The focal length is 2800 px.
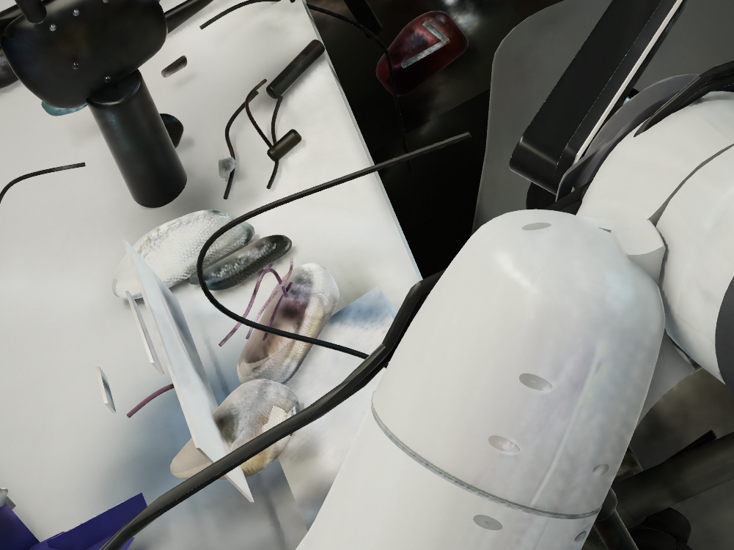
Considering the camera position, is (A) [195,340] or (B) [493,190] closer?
(A) [195,340]

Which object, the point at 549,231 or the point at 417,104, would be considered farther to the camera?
the point at 417,104

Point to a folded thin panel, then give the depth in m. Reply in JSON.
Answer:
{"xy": [207, 437], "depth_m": 1.798}

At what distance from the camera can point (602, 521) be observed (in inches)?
65.04

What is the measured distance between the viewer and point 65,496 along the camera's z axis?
196.3 cm

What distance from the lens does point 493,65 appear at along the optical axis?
2.641 metres

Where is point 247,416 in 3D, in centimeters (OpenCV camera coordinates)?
(-7.9, 9.3, 184.3)

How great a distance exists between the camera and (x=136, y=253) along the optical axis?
1.935 metres

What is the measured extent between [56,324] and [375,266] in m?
0.269

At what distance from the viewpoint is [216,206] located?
2.113 meters

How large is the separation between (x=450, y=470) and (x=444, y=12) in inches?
64.94

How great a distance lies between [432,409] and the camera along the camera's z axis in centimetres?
117.3

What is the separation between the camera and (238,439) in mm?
1841

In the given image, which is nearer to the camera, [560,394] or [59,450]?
[560,394]

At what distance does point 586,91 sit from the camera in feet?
5.102

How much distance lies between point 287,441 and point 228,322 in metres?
0.185

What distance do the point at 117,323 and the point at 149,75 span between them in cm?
28.1

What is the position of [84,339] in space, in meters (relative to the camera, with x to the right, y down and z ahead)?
(-0.209, 0.048, 2.073)
